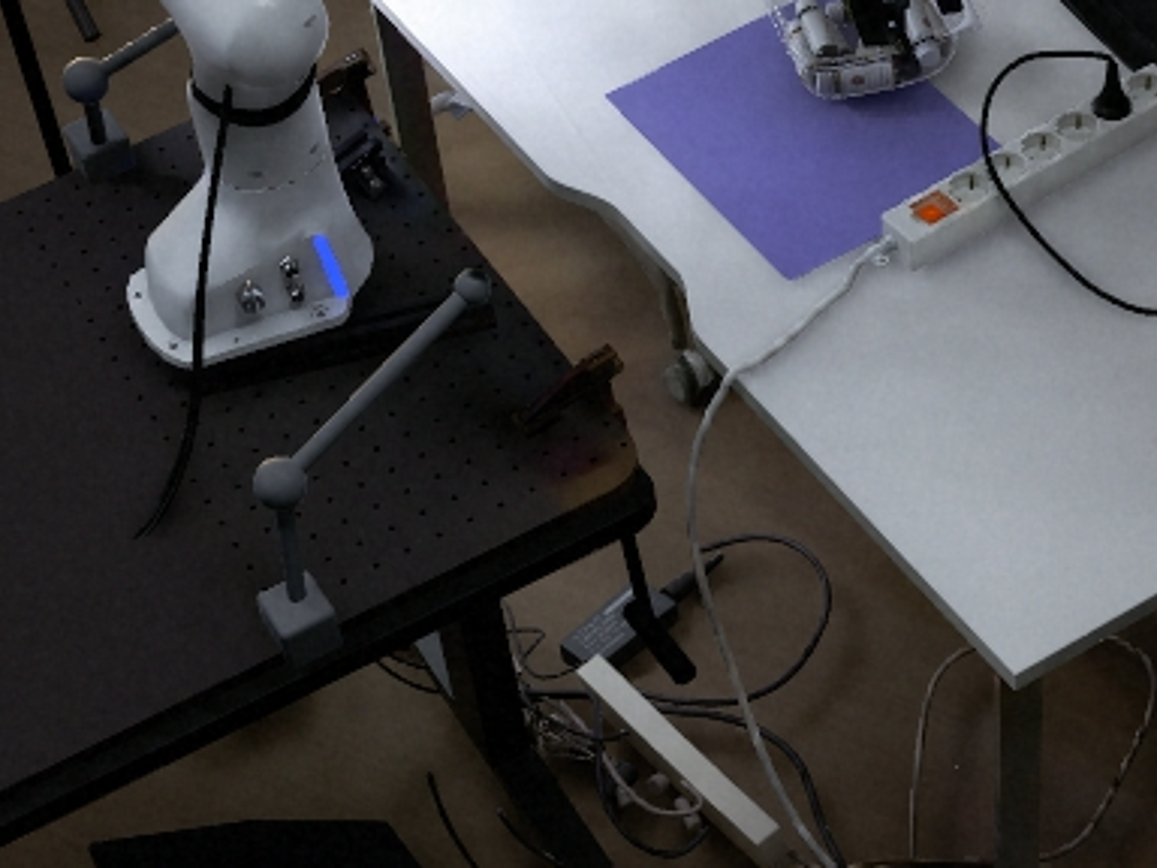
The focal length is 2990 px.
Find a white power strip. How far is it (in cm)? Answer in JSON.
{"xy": [1037, 176], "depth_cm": 272.8}
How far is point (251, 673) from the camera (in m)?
2.44
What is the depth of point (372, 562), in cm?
249.9
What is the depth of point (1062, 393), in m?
2.59
